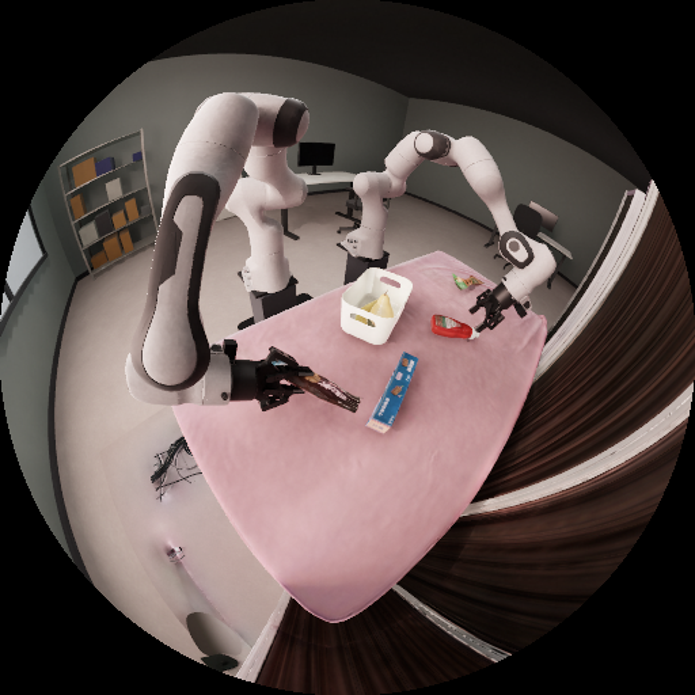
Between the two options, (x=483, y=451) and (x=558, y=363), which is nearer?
(x=483, y=451)

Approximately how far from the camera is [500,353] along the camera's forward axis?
725 mm

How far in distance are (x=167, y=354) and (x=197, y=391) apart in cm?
13.7

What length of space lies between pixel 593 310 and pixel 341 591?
93.3 cm

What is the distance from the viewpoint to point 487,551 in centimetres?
33.8

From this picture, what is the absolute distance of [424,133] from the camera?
0.48 meters

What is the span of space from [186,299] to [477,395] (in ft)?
2.25

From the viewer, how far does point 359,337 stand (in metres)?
0.68

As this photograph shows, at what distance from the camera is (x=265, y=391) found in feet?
1.37

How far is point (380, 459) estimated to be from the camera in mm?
465

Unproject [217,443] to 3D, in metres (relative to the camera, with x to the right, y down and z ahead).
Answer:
(-0.280, 0.206, 0.438)

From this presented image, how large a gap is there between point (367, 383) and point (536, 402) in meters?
0.60

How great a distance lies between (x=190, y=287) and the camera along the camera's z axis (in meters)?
0.21

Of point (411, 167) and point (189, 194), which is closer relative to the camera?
point (189, 194)

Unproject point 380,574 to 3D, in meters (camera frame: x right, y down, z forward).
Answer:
(0.061, 0.420, 0.299)

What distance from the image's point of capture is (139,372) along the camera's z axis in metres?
0.20

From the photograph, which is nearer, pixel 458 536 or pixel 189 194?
pixel 189 194

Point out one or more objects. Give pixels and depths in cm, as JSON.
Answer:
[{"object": "white bin", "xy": [365, 284], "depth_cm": 78.5}, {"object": "red ketchup bottle", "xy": [451, 325], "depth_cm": 72.6}, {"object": "blue cookie box", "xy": [378, 417], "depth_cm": 47.0}]
